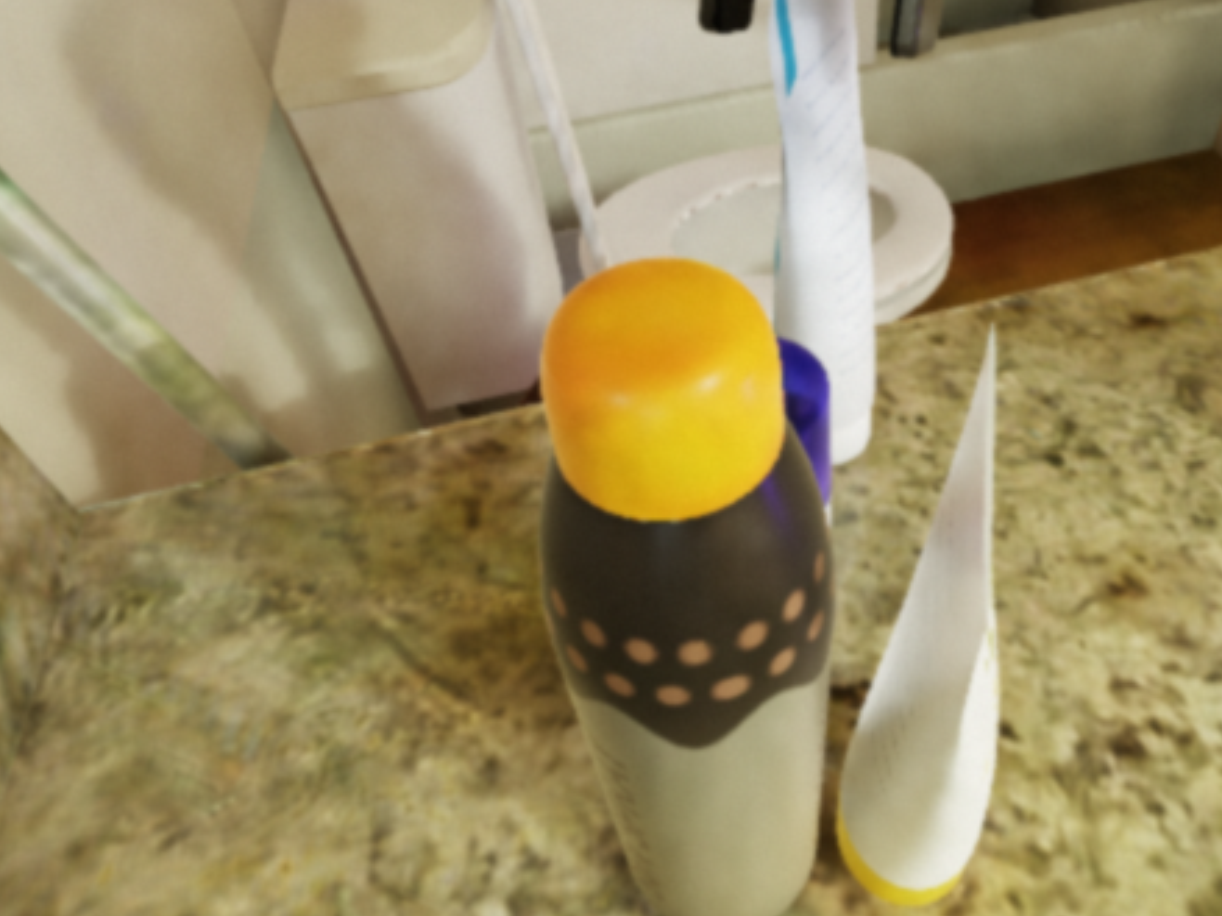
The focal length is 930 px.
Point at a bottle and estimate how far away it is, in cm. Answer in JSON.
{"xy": [649, 477], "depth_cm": 12.0}
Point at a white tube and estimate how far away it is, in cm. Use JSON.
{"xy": [917, 858], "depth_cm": 19.9}
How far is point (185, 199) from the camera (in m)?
0.565
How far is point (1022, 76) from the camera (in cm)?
171.1
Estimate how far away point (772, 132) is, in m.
1.657
